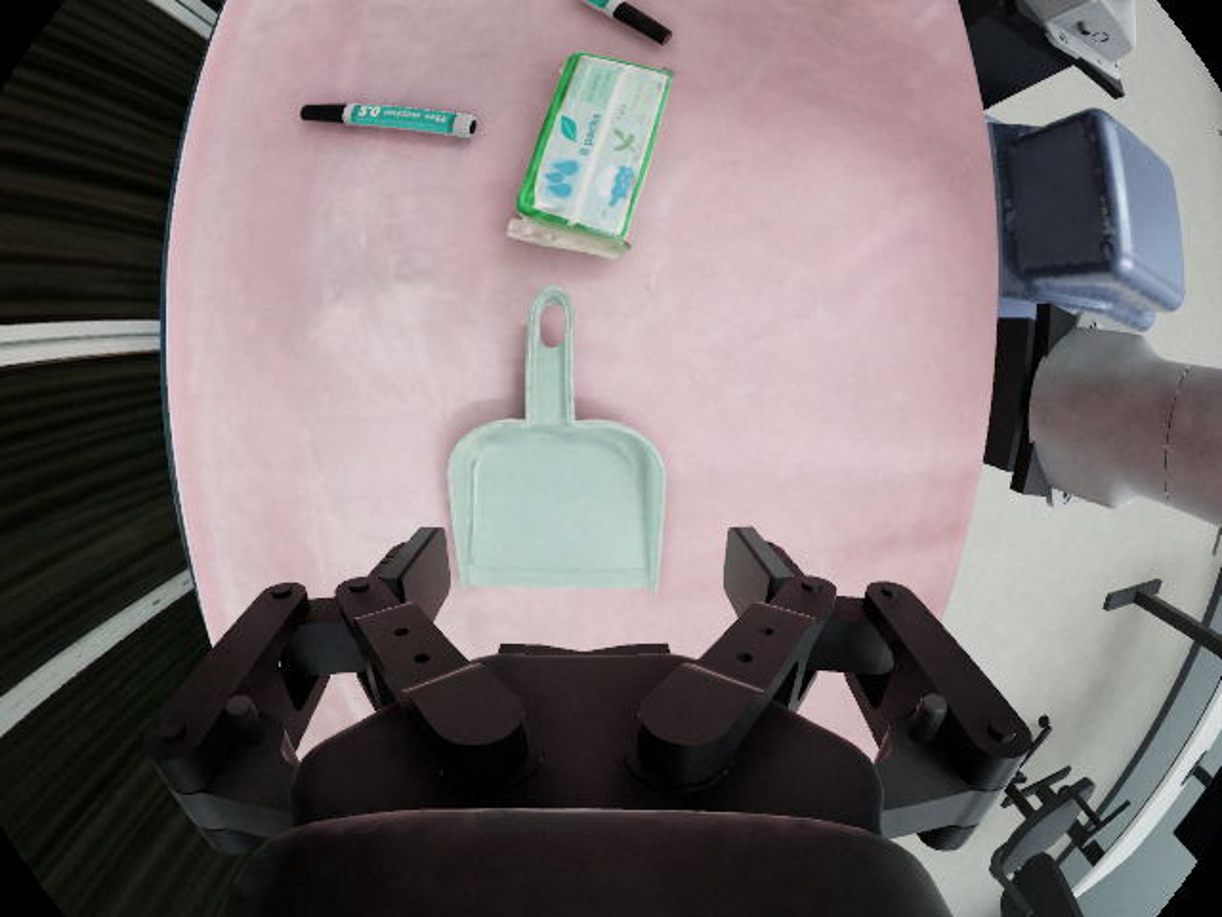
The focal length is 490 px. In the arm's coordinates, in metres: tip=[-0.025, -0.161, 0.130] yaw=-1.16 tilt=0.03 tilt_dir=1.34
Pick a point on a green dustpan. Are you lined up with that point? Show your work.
Green dustpan: pixel (522, 482)
Spot straight below the gripper: (594, 443)
Error right in the image ~ -0.049 m
Error up in the image ~ -0.027 m
Image right, in the arm's axes = (cos(yaw), sin(yaw)) = (cos(-1.16), sin(-1.16)) = (0.399, -0.917)
Image up, in the arm's axes = (-sin(yaw), cos(yaw)) = (0.917, 0.399)
Move = error right * image right + error up * image up = -0.049 * (0.399, -0.917) + (-0.027) * (0.917, 0.399) = (-0.044, 0.034) m
Target = tip + move = (-0.025, -0.161) + (-0.044, 0.034) = (-0.069, -0.127) m
Length of the move = sqrt((-0.044)**2 + 0.034**2) = 0.056 m
Lined up (within 0.02 m)? 0.056 >= 0.02, so no
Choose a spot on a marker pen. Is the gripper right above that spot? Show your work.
Marker pen: pixel (464, 128)
Spot straight below the gripper: (594, 443)
Error right in the image ~ -0.088 m
Error up in the image ~ 0.214 m
Image right, in the arm's axes = (cos(yaw), sin(yaw)) = (cos(-1.16), sin(-1.16)) = (0.399, -0.917)
Image up, in the arm's axes = (-sin(yaw), cos(yaw)) = (0.917, 0.399)
Move = error right * image right + error up * image up = -0.088 * (0.399, -0.917) + 0.214 * (0.917, 0.399) = (0.161, 0.166) m
Target = tip + move = (-0.025, -0.161) + (0.161, 0.166) = (0.136, 0.005) m
Length of the move = sqrt(0.161**2 + 0.166**2) = 0.231 m
Lined up (within 0.02 m)? 0.231 >= 0.02, so no
